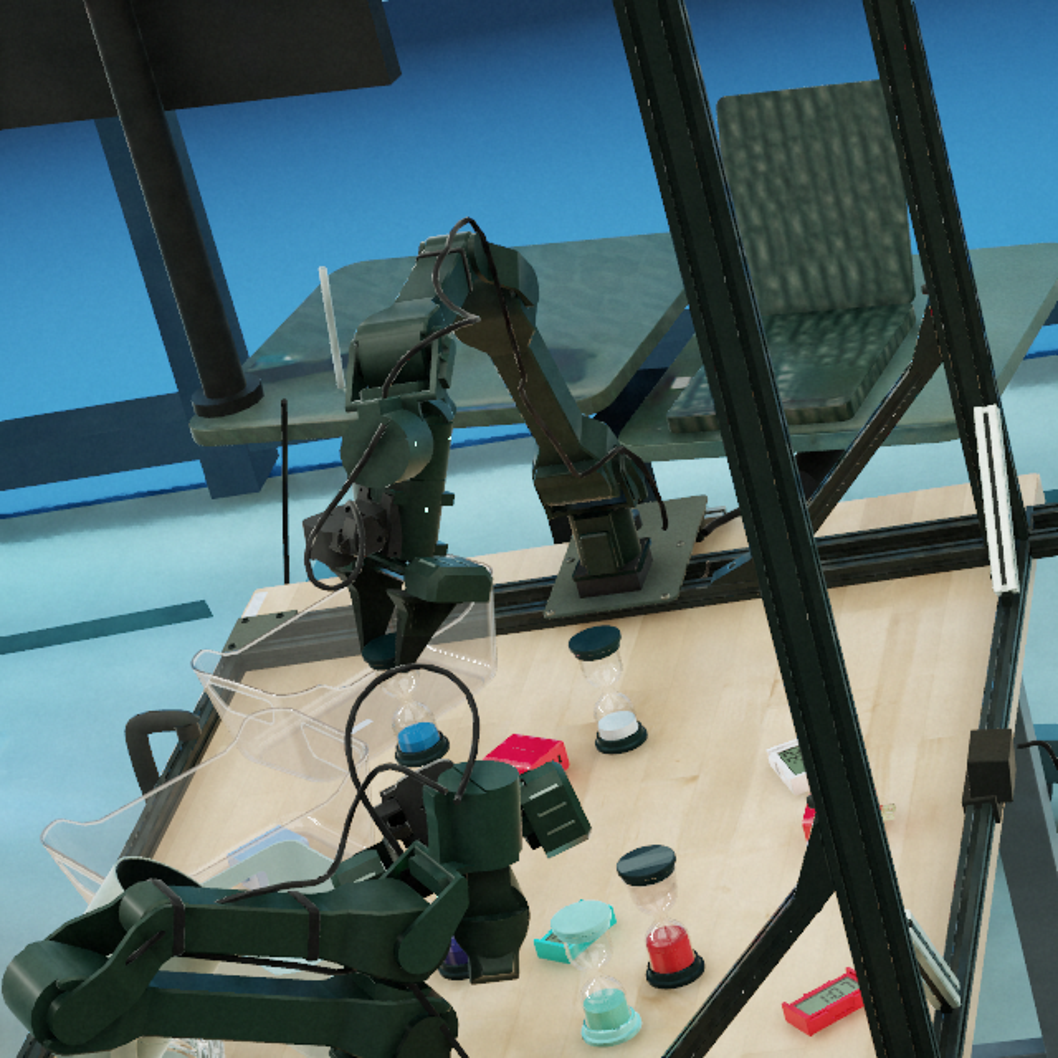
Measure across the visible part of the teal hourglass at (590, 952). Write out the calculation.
Physical size ≈ 11.0 cm
Endpoints: (576, 902), (616, 1044)
Size in pixels = sqrt((616 - 576)^2 + (1044 - 902)^2) = 148 px
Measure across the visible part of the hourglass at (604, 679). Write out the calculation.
Physical size ≈ 10.9 cm
Endpoints: (591, 628), (624, 752)
Size in pixels = sqrt((624 - 591)^2 + (752 - 628)^2) = 128 px
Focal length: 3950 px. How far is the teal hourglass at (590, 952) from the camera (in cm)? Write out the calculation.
Distance = focal length * physical size / size in pixels = 3950 * 11.0 / 148 = 293.6 cm
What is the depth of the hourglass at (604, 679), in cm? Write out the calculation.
Distance = focal length * physical size / size in pixels = 3950 * 10.9 / 128 = 336.4 cm
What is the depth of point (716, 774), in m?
3.286
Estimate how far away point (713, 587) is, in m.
3.568
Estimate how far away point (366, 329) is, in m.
3.109
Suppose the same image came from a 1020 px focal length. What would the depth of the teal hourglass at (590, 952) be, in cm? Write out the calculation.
Distance = focal length * physical size / size in pixels = 1020 * 11.0 / 148 = 75.8 cm
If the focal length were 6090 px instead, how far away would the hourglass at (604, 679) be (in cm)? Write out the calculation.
Distance = focal length * physical size / size in pixels = 6090 * 10.9 / 128 = 518.6 cm
